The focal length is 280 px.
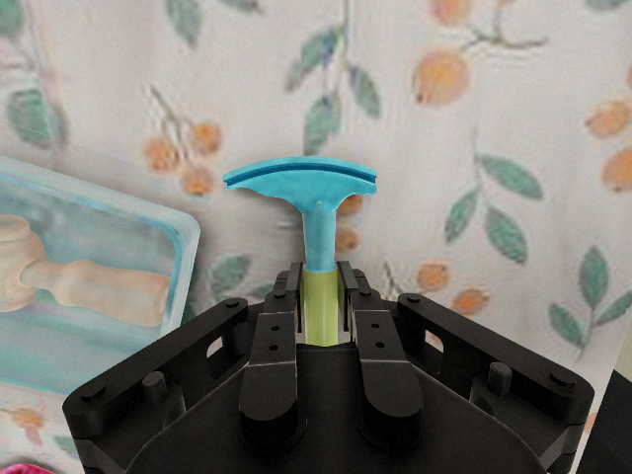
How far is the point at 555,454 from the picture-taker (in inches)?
2.59

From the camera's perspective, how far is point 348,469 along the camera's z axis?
52 millimetres

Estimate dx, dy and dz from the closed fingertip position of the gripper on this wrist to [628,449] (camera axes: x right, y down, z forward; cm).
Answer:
(36.9, 22.8, 17.6)

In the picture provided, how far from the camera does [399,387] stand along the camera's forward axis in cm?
5.9

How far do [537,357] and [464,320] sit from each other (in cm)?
2.2

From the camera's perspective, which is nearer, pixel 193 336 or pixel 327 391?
pixel 327 391

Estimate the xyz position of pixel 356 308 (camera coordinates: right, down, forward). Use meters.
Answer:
(0.015, 0.027, 0.104)

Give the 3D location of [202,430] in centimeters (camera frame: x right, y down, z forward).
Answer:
(-2.5, 4.2, 6.0)

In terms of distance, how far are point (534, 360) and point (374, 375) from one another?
49 millimetres

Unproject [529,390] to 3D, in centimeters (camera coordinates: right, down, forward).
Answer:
(5.5, 3.9, 7.1)

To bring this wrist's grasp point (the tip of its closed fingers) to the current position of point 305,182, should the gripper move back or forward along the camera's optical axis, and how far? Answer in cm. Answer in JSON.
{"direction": "back", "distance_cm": 2.0}

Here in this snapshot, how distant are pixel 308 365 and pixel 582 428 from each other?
68mm

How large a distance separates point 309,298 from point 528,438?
0.105 m

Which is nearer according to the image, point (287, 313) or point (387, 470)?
point (387, 470)

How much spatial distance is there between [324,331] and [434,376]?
69mm

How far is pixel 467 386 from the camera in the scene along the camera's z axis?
8.7 cm

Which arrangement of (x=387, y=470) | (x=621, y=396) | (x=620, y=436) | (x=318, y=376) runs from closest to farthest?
(x=387, y=470)
(x=318, y=376)
(x=620, y=436)
(x=621, y=396)

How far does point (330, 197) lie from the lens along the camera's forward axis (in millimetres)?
137

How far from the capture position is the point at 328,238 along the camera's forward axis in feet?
0.473

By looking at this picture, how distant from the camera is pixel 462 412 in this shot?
0.206 feet

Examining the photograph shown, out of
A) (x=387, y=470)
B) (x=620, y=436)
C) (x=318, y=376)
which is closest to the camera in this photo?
(x=387, y=470)

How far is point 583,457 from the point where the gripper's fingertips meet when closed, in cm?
48.0

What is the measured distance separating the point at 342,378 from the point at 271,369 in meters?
0.020

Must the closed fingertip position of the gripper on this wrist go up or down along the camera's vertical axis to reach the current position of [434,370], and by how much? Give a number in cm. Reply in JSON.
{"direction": "down", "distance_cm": 2.3}

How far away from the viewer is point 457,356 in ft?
0.290

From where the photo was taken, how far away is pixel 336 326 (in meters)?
0.161

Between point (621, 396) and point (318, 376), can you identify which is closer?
point (318, 376)
